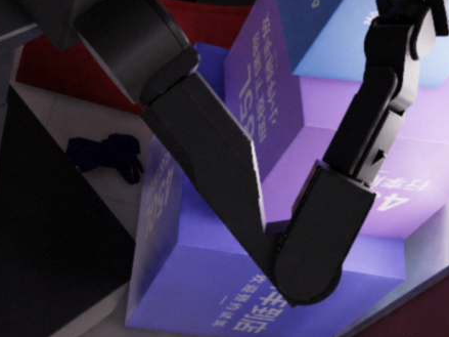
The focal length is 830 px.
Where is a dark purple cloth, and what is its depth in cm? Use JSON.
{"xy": [115, 155], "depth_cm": 215.7}
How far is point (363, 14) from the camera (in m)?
1.291
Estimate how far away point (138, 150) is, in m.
2.225
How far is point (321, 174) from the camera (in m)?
1.050
